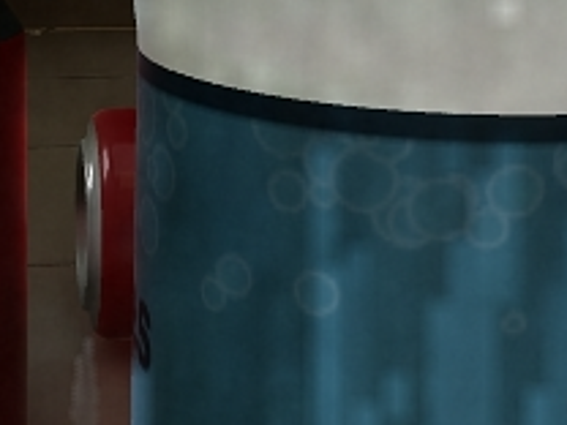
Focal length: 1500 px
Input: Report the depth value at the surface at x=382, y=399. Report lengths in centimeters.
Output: Roughly 13.4 cm from the viewpoint.
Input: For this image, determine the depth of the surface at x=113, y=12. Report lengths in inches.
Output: About 35.8 in from the camera.
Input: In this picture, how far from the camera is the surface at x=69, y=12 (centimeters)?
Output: That's 90.3 cm.
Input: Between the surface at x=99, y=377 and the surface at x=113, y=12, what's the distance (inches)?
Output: About 21.1 in, straight-line.
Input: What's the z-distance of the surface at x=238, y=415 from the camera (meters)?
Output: The depth is 0.141 m.
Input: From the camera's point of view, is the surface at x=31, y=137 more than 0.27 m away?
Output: yes
